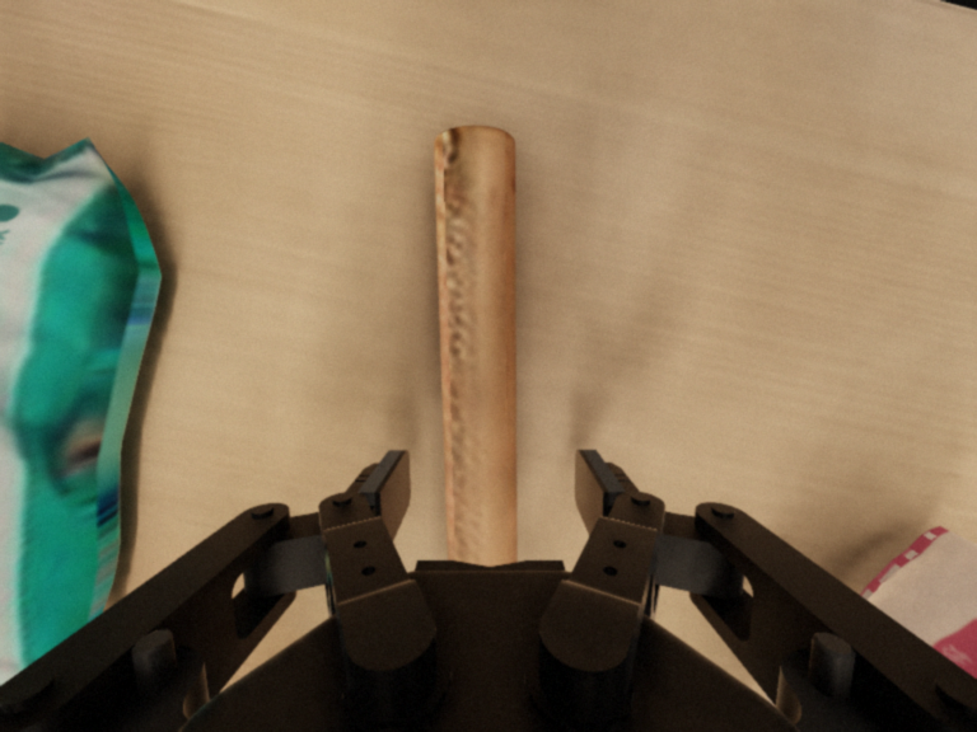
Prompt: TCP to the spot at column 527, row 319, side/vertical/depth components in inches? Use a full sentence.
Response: Getting the fingertips onto the spot at column 527, row 319 requires moving 0.6 inches to the right, 2.3 inches up and 0.8 inches forward.

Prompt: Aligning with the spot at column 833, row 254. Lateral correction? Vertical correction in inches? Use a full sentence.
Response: In the wrist camera view, aligning the jaws with the spot at column 833, row 254 takes a move of 5.3 inches to the right and 3.3 inches up.

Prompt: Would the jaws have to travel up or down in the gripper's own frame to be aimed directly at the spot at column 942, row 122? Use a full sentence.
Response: In the gripper's frame, pointing straight at the spot at column 942, row 122 requires the gripper to move up.

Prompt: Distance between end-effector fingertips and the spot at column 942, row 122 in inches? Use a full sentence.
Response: Right now, the spot at column 942, row 122 is 8.5 inches from the gripper tips.

